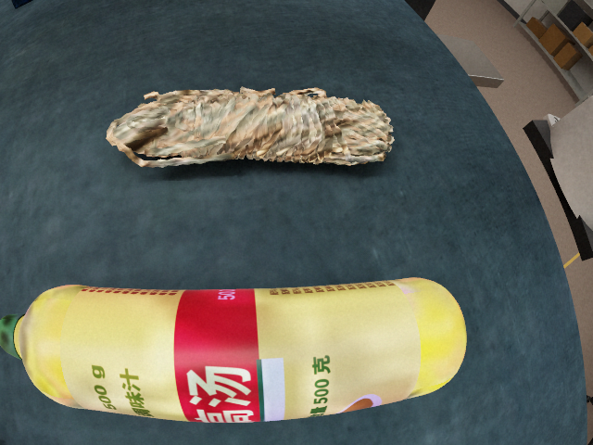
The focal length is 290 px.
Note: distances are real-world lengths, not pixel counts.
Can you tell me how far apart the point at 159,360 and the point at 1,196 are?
19.8 centimetres

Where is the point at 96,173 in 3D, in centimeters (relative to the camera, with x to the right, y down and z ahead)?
(-13.2, -3.2, 16.2)

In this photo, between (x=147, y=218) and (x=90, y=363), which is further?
(x=147, y=218)

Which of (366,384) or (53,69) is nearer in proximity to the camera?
(366,384)

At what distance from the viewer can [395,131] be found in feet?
0.699

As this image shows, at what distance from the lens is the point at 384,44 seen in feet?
0.843

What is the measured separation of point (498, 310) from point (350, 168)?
153 millimetres

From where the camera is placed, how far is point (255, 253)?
163 mm

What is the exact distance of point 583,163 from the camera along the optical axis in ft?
0.647

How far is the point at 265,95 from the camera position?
0.163 metres

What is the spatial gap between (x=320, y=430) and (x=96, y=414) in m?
0.128

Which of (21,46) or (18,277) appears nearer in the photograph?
(18,277)

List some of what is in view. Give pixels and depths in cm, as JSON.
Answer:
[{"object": "yellow cylinder", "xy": [75, 367], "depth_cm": 7.7}]

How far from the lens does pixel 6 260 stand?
0.129m

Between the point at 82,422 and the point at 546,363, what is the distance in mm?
344

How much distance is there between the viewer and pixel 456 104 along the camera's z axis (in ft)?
0.800

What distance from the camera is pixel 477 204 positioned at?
204 mm

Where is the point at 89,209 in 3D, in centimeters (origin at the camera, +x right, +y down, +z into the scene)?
(-13.1, -0.8, 15.3)
